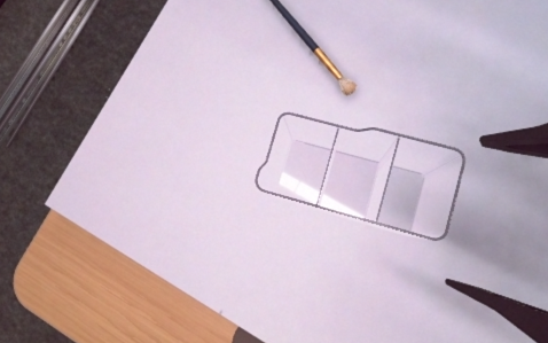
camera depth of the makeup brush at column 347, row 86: 36.5 cm
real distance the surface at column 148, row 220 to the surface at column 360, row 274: 19.7 cm
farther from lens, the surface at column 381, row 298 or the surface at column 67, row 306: the surface at column 67, row 306
